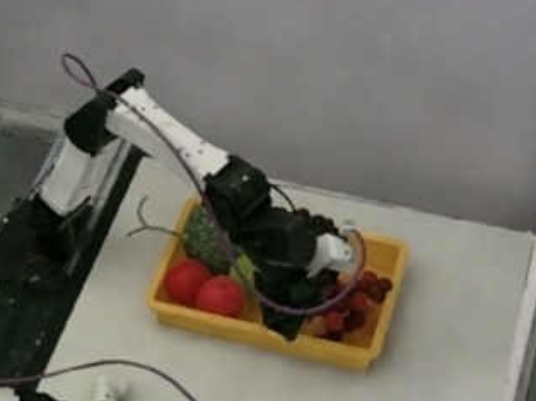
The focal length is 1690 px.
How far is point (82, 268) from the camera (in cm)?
276.2
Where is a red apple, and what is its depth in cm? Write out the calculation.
Position in the image: (183, 292)
Opposite edges: (173, 301), (197, 261)
Size in pixels = sqrt((197 - 173)^2 + (301 - 261)^2) = 47 px
Actual size ≈ 7.5 cm
Distance = focal length * actual size / size in pixels = 1690 * 7.5 / 47 = 269.7 cm
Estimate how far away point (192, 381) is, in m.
2.608
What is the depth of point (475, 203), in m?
2.884
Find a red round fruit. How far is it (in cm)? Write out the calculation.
Position in the image: (210, 301)
Opposite edges: (199, 291), (245, 301)
Size in pixels = sqrt((245 - 199)^2 + (301 - 291)^2) = 47 px
Actual size ≈ 7.3 cm
Distance = focal length * actual size / size in pixels = 1690 * 7.3 / 47 = 262.5 cm
